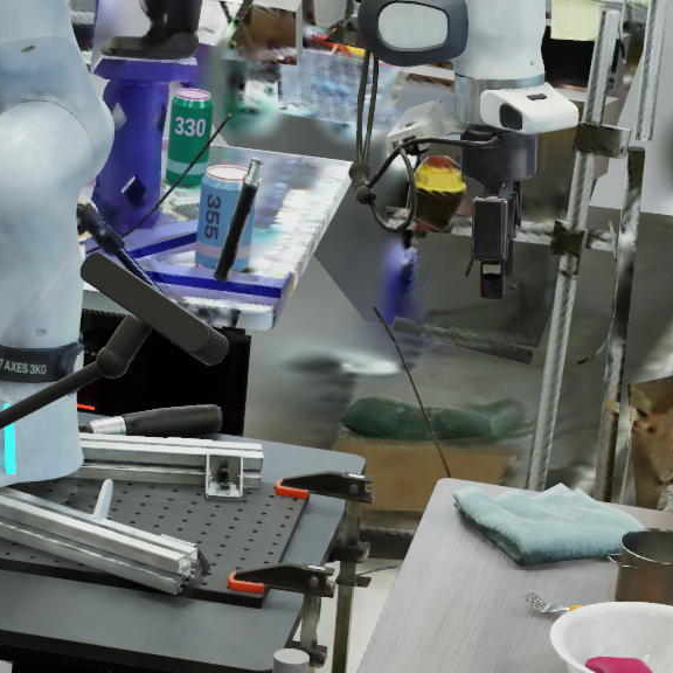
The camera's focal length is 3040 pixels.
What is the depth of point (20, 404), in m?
2.745
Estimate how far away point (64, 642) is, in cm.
294.7
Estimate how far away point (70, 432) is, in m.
3.180
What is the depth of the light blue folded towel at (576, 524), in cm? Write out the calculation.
Actual size ≈ 19.2 cm
Edges: (471, 524), (641, 524)
Apparent size = 641 − 471 = 170 px
Distance = focal length × actual size ÷ apparent size = 3040 × 19.2 ÷ 170 = 343.3 cm
